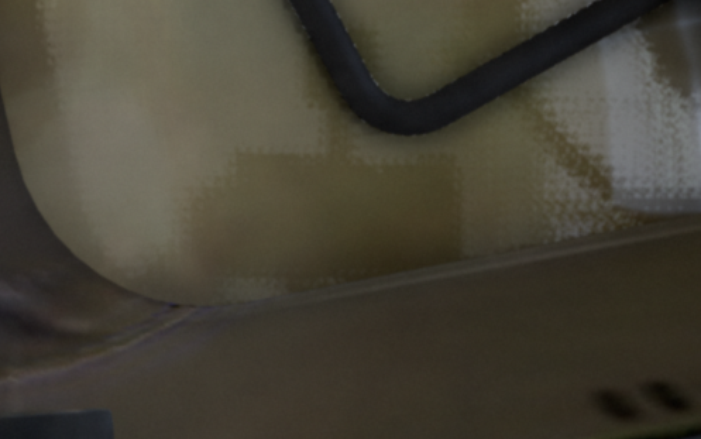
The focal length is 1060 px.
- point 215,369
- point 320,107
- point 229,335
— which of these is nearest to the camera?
point 215,369

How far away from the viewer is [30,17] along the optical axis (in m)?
0.302

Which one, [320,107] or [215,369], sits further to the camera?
[320,107]

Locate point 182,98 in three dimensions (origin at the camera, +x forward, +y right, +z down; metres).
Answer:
(0.306, -0.049, -0.035)

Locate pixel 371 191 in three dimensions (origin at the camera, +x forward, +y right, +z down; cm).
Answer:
(31.0, 0.6, -0.8)

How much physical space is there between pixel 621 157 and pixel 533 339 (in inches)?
3.64

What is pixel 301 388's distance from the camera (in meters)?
0.237

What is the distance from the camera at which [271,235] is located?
0.310 meters

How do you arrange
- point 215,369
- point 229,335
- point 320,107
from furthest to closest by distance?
point 320,107 > point 229,335 > point 215,369

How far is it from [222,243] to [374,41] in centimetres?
7.3

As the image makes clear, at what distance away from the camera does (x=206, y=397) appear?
0.795ft

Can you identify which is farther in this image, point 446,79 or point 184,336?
point 446,79

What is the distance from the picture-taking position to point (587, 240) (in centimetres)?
30.8

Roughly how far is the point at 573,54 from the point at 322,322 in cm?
10.6

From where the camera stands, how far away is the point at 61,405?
0.757ft

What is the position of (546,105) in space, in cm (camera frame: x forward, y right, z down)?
(31.0, 5.7, -3.3)

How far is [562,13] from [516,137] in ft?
0.123

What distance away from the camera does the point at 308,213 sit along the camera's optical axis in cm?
31.0

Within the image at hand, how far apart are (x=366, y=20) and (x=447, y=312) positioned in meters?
0.091

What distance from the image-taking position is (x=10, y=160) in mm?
300

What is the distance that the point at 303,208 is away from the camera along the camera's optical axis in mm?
310

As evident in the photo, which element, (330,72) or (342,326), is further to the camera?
(330,72)
